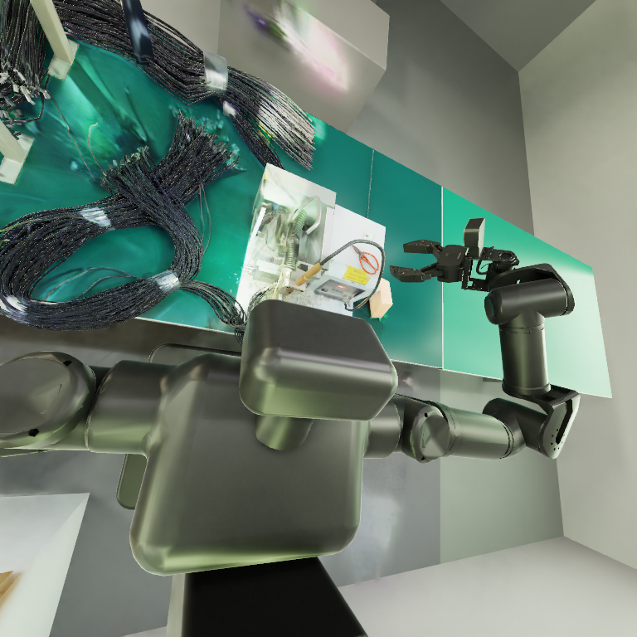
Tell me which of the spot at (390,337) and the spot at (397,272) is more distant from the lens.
the spot at (390,337)
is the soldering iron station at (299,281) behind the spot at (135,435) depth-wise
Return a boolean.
true
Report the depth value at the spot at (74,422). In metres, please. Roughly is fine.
around 0.24 metres
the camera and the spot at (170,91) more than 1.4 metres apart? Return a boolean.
false
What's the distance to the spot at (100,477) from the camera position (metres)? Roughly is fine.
around 1.16 metres
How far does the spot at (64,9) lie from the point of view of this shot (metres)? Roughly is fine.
around 0.69 metres
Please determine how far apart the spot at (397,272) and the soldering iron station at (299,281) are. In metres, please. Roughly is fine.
around 0.26 metres
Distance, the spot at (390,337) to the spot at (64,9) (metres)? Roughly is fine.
around 1.34 metres
